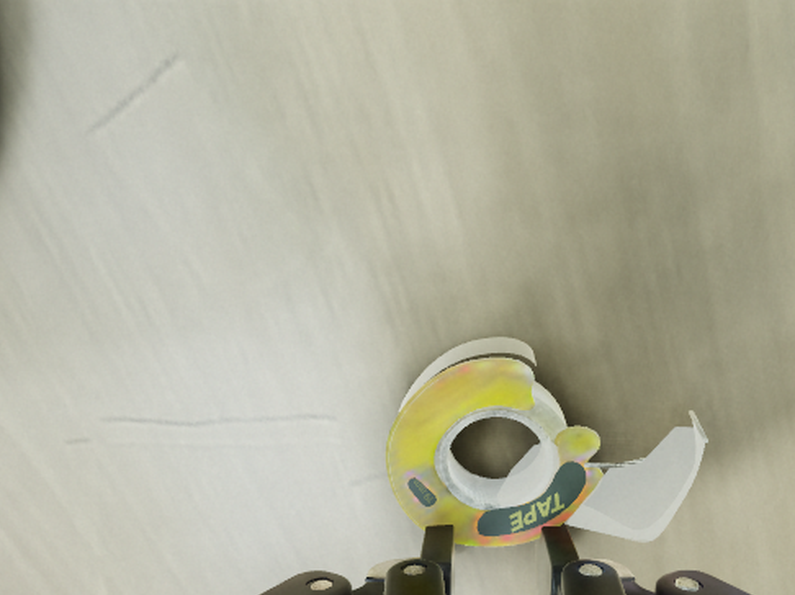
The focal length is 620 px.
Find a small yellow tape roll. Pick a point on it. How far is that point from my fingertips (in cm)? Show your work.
Where the fingertips would meet: pixel (495, 544), depth ≈ 17.5 cm
Small yellow tape roll: pixel (632, 491), depth ≈ 15.8 cm
Forward = object depth - fingertip depth = 15.8 - 17.5 = -1.7 cm
Right of the fingertips ≈ 3.4 cm
Down from the fingertips ≈ -1.8 cm
Straight-line distance = √(forward² + right² + down²) = √((-1.7)² + 3.4² + (-1.8)²) = 4.2 cm
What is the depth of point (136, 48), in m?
0.137
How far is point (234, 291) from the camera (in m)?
0.156
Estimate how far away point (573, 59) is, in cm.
13.7
